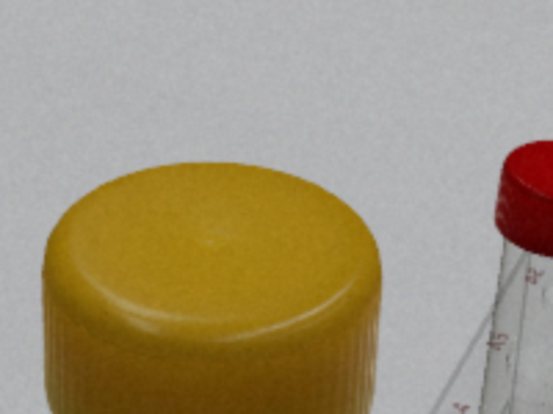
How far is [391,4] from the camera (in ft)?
2.115

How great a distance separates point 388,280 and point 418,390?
48 millimetres

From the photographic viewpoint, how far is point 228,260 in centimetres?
11.1

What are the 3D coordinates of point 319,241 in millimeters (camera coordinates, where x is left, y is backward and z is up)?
(-3, -113, -2)

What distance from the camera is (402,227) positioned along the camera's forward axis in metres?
0.521

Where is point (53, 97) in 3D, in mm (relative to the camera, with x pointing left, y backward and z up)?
(70, -581, 34)

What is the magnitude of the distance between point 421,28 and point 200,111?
0.308 ft

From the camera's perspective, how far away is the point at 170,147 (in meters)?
0.556

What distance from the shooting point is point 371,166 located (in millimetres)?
549

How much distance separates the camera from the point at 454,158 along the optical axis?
1.820ft

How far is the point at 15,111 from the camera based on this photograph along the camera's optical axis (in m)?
0.573

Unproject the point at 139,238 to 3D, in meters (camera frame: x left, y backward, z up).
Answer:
(0.008, -0.113, -0.002)

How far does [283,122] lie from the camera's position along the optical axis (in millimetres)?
571

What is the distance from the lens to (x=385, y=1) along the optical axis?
0.646 m
